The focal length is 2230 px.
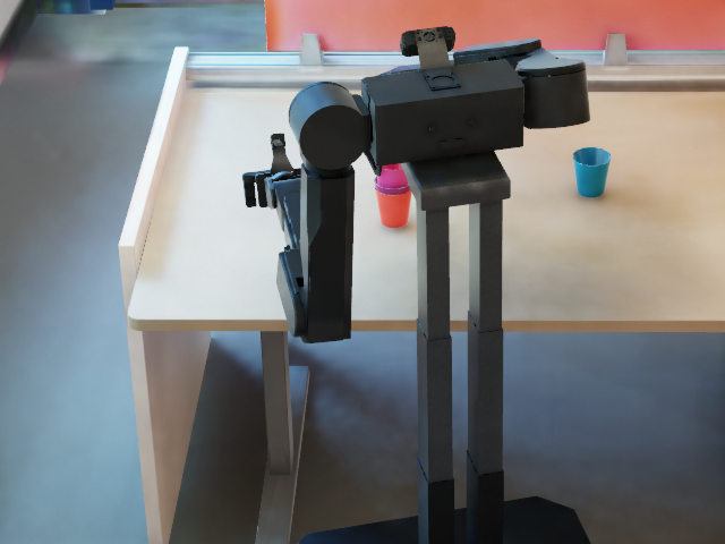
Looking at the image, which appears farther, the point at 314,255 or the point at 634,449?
the point at 634,449

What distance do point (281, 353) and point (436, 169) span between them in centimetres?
114.3

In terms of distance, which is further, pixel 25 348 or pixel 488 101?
pixel 25 348

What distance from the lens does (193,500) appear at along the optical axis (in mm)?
4995

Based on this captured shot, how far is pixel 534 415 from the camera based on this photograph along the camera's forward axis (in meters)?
5.230

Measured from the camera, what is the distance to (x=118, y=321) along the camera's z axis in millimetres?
5615

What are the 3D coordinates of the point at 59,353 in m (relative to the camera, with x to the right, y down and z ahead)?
(-0.747, 0.200, 5.503)

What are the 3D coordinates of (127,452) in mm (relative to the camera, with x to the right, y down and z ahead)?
(-543, 417, 5151)

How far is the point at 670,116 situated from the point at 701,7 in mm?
259

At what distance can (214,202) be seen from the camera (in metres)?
4.643

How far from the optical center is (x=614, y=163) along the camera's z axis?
4733mm

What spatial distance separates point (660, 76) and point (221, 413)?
50.91 inches

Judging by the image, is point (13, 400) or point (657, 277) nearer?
point (657, 277)

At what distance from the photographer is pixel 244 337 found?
553.9 cm

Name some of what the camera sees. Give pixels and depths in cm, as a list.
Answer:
- blue plastic cup (587, 178): 458.2 cm
- red plastic cup (392, 207): 449.8 cm

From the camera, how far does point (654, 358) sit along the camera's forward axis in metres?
5.412

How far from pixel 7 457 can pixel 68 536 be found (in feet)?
1.118

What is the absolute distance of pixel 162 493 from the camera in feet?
15.672
